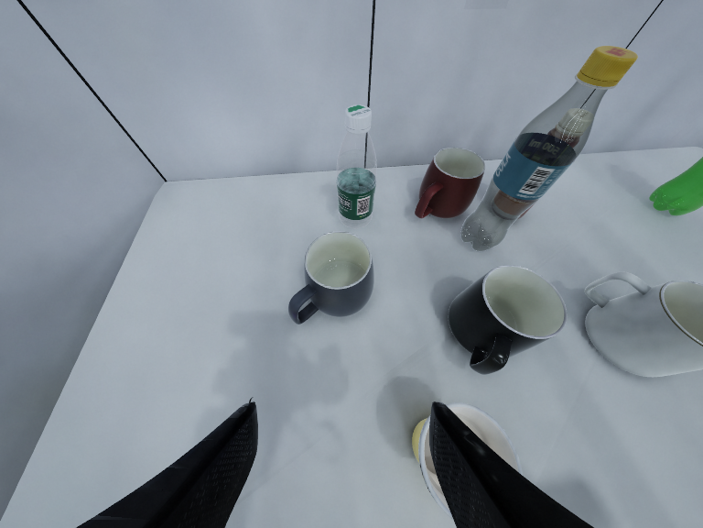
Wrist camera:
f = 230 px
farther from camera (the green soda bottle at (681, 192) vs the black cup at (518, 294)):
The green soda bottle.
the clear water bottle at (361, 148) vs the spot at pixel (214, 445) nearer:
The spot at pixel (214, 445).
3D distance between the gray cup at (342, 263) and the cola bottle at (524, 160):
10 inches.
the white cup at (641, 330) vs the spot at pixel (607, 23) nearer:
The white cup at (641, 330).
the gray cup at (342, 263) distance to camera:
14 inches.
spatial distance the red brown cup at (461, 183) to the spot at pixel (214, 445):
15 inches.
